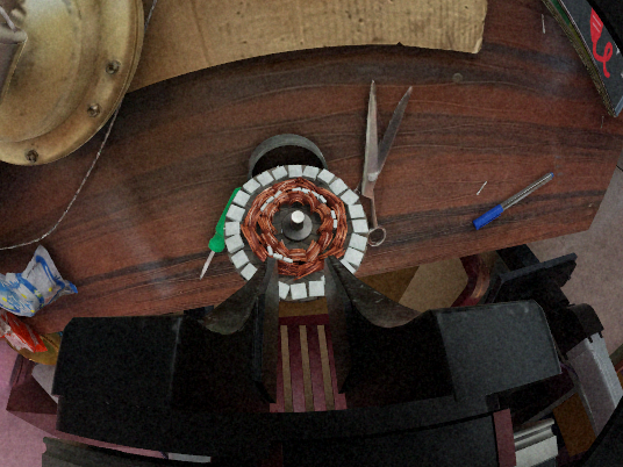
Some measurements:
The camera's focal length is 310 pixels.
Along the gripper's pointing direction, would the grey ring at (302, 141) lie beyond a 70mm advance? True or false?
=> True.
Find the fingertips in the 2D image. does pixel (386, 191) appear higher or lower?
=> In the 2D image, pixel (386, 191) appears higher than the fingertips.
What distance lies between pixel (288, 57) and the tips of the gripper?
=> My estimate: 165mm.
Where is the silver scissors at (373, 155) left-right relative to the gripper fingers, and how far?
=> Approximately 76mm to the right.
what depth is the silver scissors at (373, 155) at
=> Around 257mm.
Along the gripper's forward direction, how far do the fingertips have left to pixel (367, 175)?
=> Roughly 137mm.
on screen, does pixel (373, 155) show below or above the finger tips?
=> In the 2D image, pixel (373, 155) is above the finger tips.
